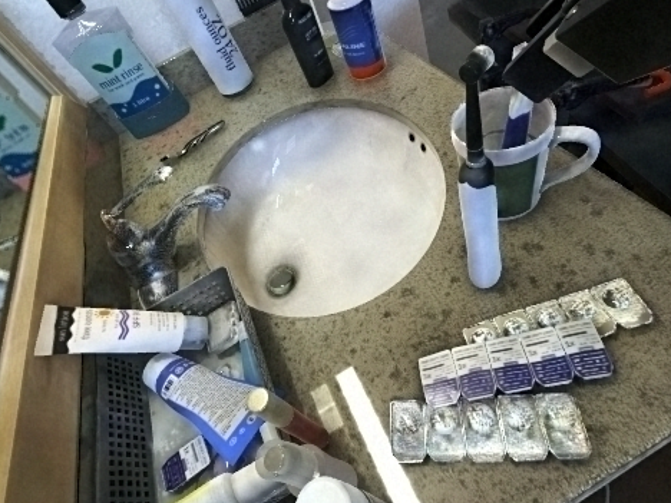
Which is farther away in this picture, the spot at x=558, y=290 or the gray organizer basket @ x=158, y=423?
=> I think the gray organizer basket @ x=158, y=423.
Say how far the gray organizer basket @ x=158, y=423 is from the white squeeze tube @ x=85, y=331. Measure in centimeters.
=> Approximately 11.8 cm.
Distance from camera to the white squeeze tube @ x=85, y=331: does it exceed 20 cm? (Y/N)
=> Y
